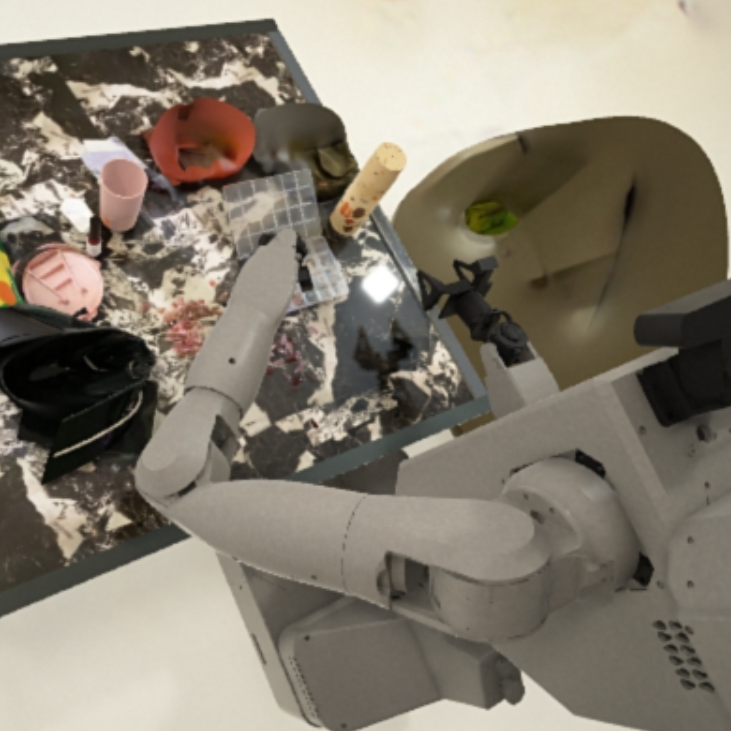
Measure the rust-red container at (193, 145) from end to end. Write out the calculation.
Real span ≈ 16.5 cm
Edge pixels: (182, 103), (222, 178)
Apparent span = √((222 - 182)² + (178 - 103)²) = 85 px
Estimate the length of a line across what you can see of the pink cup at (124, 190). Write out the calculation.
Real span ≈ 12.7 cm
Edge pixels: (124, 159), (124, 230)
Apparent span = 230 - 159 = 71 px
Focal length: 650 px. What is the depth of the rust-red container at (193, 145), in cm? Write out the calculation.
Depth = focal length × real span / apparent span = 650 × 16.5 / 85 = 126.2 cm
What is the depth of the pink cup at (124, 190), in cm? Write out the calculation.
Depth = focal length × real span / apparent span = 650 × 12.7 / 71 = 116.3 cm
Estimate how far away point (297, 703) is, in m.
1.388
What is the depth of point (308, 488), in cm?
75.6
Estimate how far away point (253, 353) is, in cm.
95.4
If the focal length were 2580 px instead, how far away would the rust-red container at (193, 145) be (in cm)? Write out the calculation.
Depth = focal length × real span / apparent span = 2580 × 16.5 / 85 = 500.8 cm
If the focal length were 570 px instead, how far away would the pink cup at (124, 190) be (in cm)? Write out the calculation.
Depth = focal length × real span / apparent span = 570 × 12.7 / 71 = 102.0 cm
